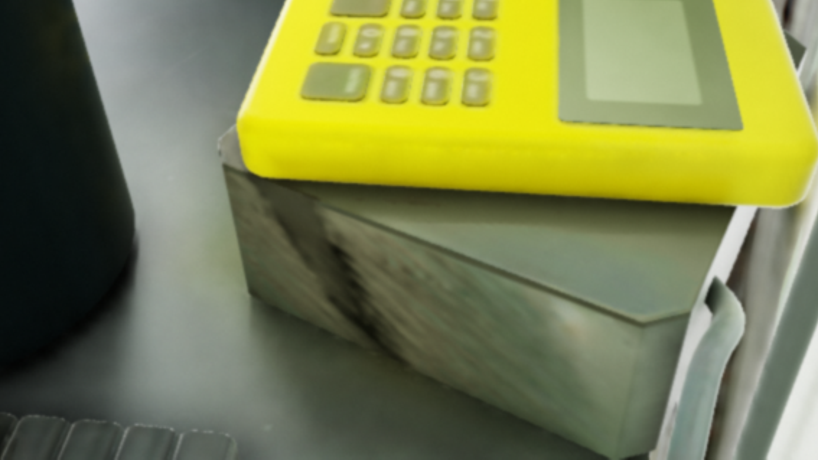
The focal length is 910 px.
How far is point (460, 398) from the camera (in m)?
0.189
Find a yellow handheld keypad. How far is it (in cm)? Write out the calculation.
Location: (397, 90)
Edge pixels: (258, 65), (804, 97)
Size in pixels = sqrt((804 - 258)^2 + (97 - 65)^2) = 547 px
True size ≈ 10.5 cm
Depth = focal length * true size / size in pixels = 910 * 10.5 / 547 = 17.5 cm
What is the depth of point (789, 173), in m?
0.159
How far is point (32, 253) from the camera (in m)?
0.189
